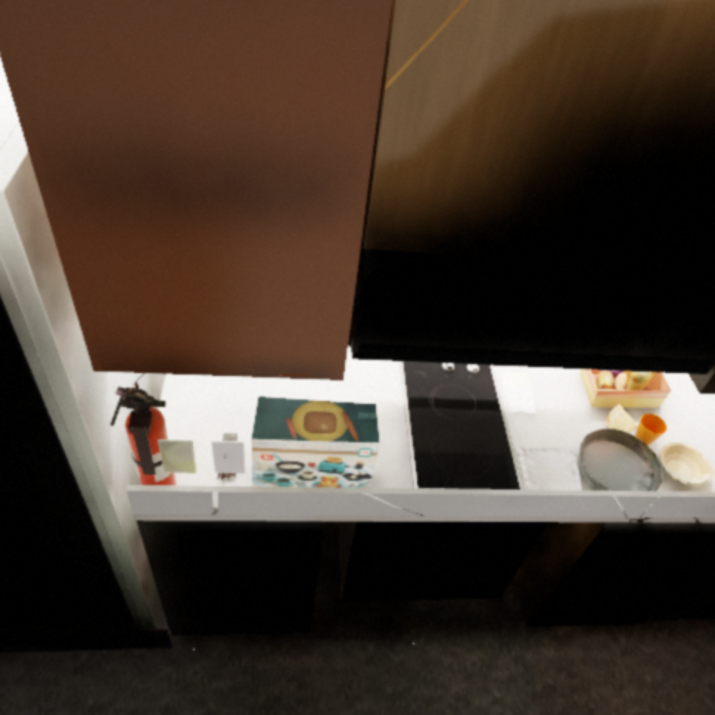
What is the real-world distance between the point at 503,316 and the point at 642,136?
1.190 feet

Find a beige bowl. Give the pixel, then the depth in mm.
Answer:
[695, 466], 1758 mm

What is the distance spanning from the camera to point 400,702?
2054mm

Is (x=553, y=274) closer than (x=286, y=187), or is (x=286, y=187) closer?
(x=286, y=187)

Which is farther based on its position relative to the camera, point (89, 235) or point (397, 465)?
point (397, 465)

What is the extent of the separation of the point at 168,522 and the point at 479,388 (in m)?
0.966

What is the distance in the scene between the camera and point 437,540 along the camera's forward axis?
1838mm

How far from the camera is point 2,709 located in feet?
6.382

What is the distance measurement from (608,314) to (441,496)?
0.628 metres

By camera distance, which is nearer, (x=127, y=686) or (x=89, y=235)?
(x=89, y=235)

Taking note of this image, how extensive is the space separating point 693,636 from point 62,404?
7.772 feet

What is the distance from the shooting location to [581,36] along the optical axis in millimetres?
771

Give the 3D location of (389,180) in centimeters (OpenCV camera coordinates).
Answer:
(4.8, -25.4, 90.2)

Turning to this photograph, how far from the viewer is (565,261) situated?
3.337 feet

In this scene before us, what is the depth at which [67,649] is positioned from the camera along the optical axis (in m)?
2.071

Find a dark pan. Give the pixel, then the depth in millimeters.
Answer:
(606, 456), 1760 millimeters

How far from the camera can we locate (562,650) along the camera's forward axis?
2223mm

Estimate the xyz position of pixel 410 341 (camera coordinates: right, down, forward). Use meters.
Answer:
(0.099, -0.029, 1.137)

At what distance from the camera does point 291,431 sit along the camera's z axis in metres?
1.425

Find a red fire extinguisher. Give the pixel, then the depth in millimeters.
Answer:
[149,422], 1323 millimeters
